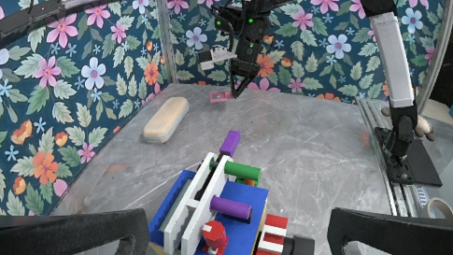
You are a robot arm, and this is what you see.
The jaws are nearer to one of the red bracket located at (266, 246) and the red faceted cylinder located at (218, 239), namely the red faceted cylinder.
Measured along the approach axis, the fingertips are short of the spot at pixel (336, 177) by 0.320 m.
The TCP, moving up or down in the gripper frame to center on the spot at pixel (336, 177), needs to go 0.098 m down.
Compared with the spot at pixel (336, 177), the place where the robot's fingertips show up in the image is lower.
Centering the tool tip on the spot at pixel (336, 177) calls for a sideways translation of 0.201 m to the right.
